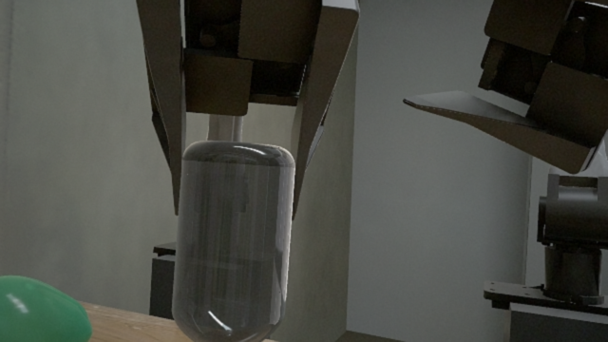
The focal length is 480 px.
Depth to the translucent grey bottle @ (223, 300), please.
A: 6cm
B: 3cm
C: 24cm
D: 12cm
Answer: C
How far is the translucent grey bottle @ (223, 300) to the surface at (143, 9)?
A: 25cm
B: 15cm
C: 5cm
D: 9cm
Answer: B
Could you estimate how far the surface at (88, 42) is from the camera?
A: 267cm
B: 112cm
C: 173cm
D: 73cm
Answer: B
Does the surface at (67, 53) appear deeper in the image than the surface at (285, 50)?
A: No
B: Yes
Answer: B
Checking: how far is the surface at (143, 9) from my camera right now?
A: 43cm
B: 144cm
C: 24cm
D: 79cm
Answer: C
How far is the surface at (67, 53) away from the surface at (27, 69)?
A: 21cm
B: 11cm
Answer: B
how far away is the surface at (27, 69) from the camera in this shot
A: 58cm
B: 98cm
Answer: B
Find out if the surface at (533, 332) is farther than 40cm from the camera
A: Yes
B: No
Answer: A
